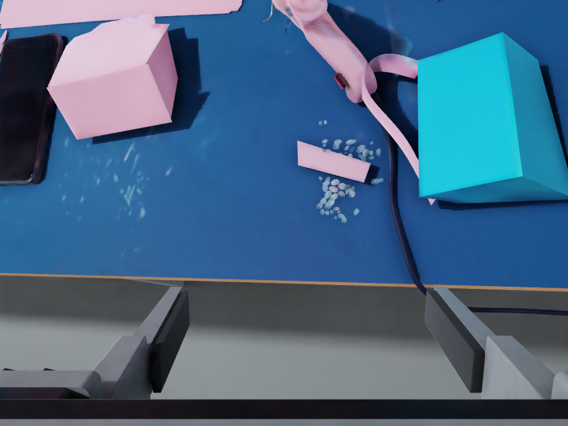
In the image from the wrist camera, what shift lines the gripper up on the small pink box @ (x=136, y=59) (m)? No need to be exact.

left 0.14 m and up 0.11 m

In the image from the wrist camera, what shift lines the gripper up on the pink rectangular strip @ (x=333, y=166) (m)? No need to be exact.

right 0.03 m and up 0.02 m

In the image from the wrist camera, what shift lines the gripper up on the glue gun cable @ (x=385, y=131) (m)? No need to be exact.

right 0.07 m and up 0.05 m

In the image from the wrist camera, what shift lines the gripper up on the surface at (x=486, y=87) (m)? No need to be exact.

right 0.13 m and up 0.08 m

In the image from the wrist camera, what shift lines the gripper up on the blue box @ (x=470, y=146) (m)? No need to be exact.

right 0.12 m and up 0.04 m

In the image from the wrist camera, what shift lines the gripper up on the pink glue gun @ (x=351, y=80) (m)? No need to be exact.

right 0.04 m and up 0.09 m

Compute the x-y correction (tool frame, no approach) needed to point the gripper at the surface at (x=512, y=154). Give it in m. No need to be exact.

right 0.14 m and up 0.04 m

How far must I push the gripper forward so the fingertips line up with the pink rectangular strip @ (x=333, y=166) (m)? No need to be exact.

approx. 0.23 m

